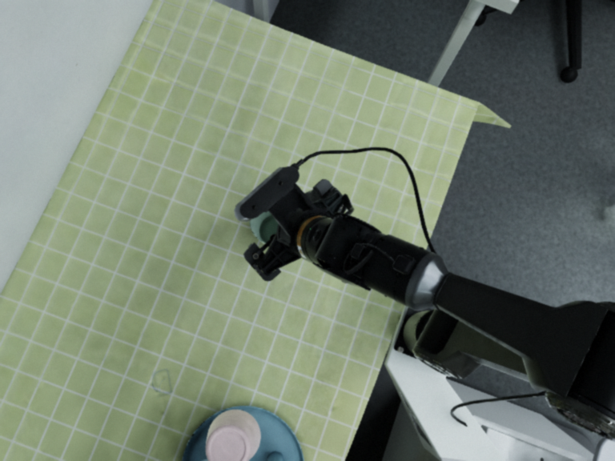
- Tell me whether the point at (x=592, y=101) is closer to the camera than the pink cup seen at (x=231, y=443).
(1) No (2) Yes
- (1) No
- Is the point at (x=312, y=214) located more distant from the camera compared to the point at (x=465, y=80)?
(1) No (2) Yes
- (1) No
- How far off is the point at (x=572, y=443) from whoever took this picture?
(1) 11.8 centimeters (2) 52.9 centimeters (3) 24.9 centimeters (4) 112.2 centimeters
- (4) 112.2 centimeters
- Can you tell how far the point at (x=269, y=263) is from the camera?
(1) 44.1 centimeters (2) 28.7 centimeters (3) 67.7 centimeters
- (3) 67.7 centimeters
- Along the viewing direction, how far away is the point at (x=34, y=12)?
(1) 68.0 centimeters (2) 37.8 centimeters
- (1) 68.0 centimeters
